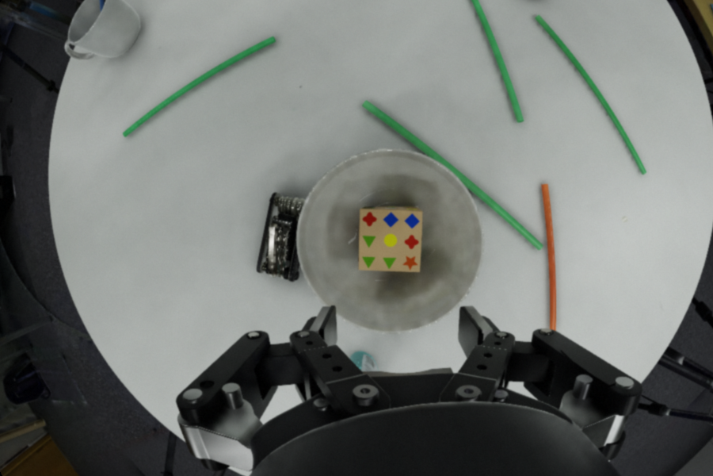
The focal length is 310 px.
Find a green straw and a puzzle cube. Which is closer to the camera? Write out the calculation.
Green straw: at (394, 124), depth ≈ 30.6 cm
Puzzle cube: at (383, 231), depth ≈ 26.3 cm
Comparison: 26.3 < 30.6
Closer to the camera: puzzle cube
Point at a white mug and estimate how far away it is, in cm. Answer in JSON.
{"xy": [103, 26], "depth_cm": 21.4}
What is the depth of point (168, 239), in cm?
32.8
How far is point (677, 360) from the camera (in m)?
0.487
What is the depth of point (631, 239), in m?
0.328
